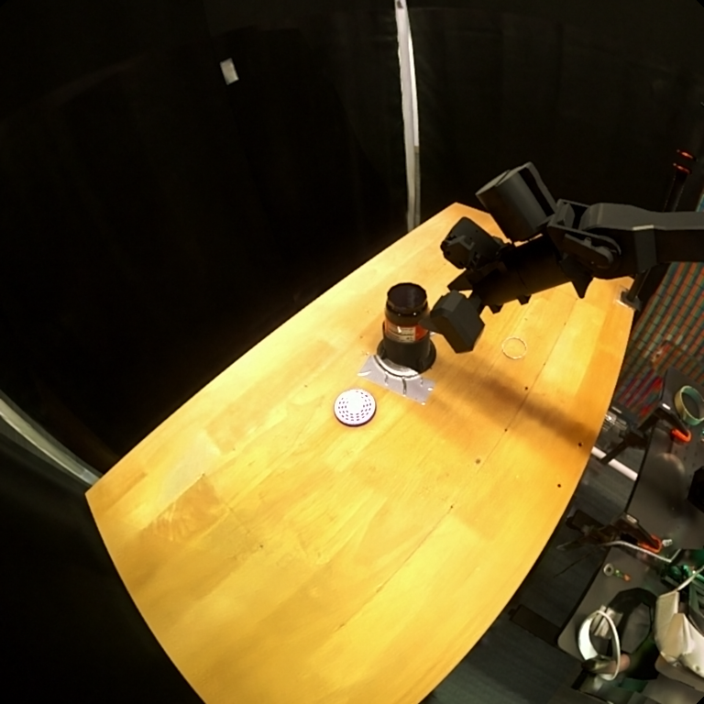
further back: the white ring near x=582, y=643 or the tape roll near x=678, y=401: The tape roll.
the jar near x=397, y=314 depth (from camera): 484 millimeters.
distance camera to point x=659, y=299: 779 millimeters.
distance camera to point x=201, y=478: 469 millimeters.
